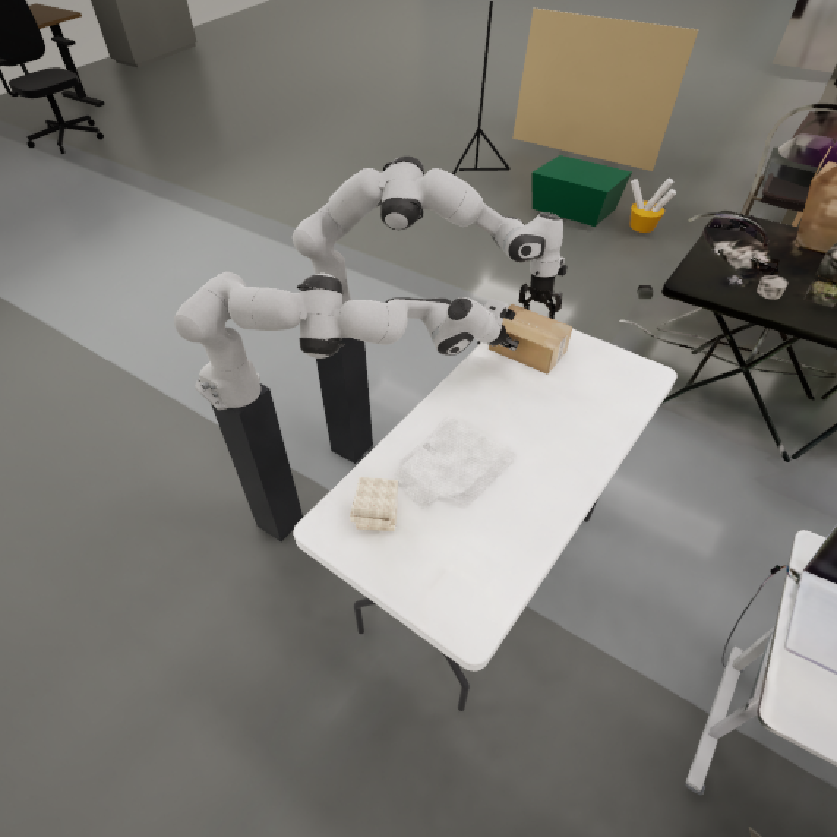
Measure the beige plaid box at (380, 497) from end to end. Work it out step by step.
Real span ≈ 10.5 cm
Opposite edges: (355, 495), (396, 499)
Apparent span = √((396 - 355)² + (499 - 495)²) = 41 px
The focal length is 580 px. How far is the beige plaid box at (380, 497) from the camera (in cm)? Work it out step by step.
Depth = focal length · real span / apparent span = 580 · 10.5 / 41 = 148.5 cm
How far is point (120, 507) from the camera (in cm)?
254.9
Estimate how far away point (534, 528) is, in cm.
150.6
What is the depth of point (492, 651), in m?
1.304
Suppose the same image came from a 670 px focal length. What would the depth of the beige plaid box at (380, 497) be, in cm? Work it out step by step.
Depth = focal length · real span / apparent span = 670 · 10.5 / 41 = 171.6 cm
